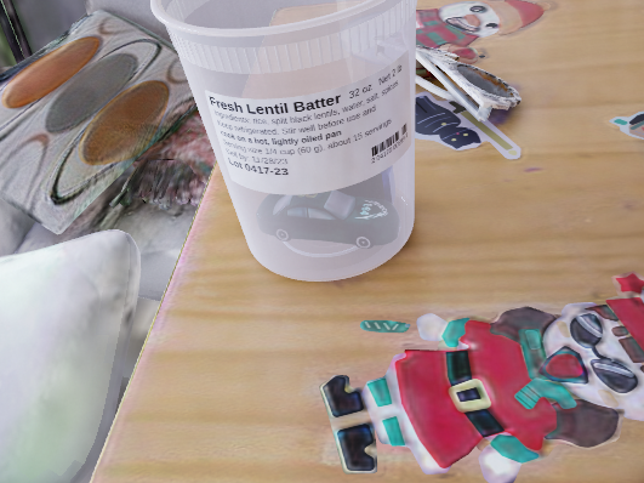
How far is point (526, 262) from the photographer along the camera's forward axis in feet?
1.25

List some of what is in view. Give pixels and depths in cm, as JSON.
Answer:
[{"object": "patterned cushion", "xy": [98, 100], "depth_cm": 139.0}, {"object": "translucent tub", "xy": [300, 165], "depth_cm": 33.8}]

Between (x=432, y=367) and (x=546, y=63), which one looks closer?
(x=432, y=367)

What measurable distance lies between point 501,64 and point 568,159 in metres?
0.12

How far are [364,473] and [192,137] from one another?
1.24 m

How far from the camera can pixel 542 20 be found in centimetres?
57.2

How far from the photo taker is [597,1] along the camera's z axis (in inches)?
22.92

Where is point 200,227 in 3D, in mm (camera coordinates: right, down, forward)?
(-66, -8, 438)

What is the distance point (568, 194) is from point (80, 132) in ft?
3.56

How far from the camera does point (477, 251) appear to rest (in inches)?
15.40

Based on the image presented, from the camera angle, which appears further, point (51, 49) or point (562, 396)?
point (51, 49)

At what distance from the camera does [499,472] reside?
297mm

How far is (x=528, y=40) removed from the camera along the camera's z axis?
55.1 cm

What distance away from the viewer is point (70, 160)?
1.32 meters

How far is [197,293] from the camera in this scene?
396 mm

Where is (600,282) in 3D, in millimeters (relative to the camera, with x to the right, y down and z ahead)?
(122, 17, 364)

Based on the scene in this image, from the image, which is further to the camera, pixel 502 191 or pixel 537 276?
pixel 502 191

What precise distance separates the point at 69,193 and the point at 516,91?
3.210 feet
